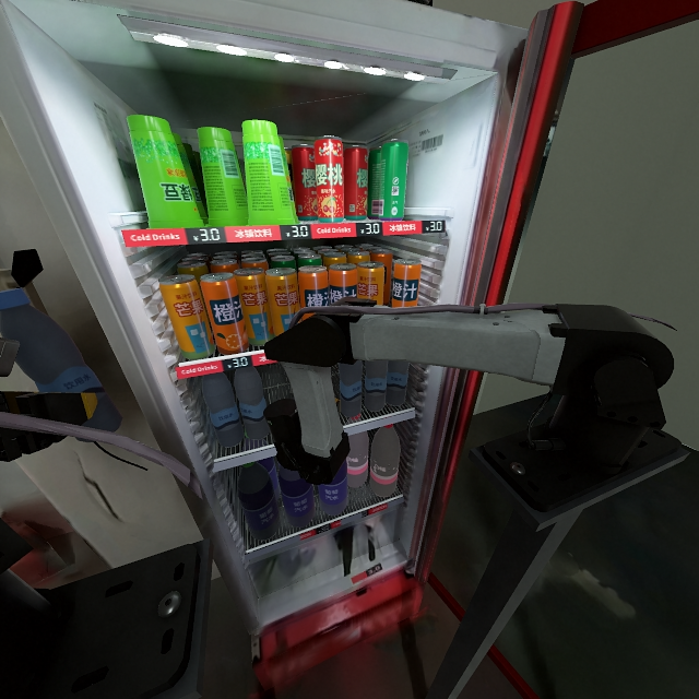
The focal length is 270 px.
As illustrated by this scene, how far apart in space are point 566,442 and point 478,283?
290 millimetres

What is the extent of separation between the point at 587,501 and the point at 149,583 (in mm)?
342

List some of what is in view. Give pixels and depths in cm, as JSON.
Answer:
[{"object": "purple drink bottle", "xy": [258, 495], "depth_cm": 68.4}, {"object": "water bottle", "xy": [372, 390], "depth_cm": 68.1}, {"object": "green container", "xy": [170, 196], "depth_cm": 39.2}]

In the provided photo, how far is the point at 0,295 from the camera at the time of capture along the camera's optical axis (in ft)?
1.00

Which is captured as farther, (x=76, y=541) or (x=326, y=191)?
(x=76, y=541)

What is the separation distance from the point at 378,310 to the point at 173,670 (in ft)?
0.89

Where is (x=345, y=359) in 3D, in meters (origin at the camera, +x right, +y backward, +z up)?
(-0.005, -0.325, -0.012)

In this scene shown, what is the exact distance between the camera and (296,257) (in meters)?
0.65

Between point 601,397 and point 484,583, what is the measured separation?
40.7 centimetres

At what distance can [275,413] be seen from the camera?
464 millimetres

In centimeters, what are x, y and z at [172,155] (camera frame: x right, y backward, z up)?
(-25.1, -38.3, 27.4)

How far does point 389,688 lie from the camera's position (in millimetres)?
915

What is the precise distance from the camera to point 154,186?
0.38 metres

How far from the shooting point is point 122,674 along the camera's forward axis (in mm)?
143

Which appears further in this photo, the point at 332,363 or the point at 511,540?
the point at 511,540

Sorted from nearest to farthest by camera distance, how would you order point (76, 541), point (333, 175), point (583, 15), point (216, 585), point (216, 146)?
point (583, 15)
point (216, 146)
point (333, 175)
point (216, 585)
point (76, 541)

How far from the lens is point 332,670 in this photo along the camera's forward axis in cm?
95.2

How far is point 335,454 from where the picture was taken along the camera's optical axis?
444 mm
